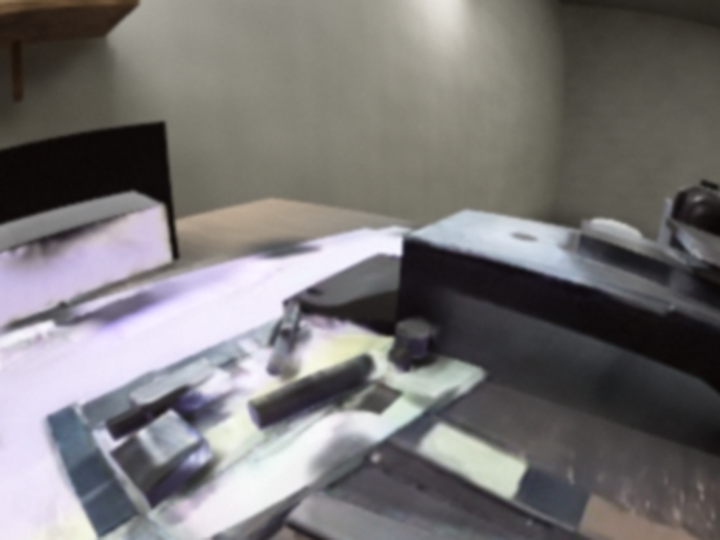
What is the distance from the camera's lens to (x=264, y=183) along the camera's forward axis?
112.9 centimetres

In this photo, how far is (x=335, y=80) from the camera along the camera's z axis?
125.0cm

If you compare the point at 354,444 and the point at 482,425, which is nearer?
the point at 354,444

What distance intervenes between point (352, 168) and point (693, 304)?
4.383ft

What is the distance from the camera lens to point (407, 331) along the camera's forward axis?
0.734 feet

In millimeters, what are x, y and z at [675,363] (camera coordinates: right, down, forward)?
(167, 40, 159)

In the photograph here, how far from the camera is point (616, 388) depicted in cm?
18.0

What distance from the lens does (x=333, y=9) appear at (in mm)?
1161

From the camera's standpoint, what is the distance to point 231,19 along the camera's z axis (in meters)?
0.896

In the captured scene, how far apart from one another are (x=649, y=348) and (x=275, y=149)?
1111 mm

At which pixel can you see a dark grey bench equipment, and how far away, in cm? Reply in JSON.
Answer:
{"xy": [614, 310], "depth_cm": 17.3}

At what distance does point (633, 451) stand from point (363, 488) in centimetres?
14.7

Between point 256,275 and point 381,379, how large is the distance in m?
0.182

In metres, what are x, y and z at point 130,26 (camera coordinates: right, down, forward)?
(-0.491, -0.592, 0.697)

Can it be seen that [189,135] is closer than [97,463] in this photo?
No

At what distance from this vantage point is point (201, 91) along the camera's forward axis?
0.894 metres

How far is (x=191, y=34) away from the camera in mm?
823

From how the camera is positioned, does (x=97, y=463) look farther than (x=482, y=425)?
No
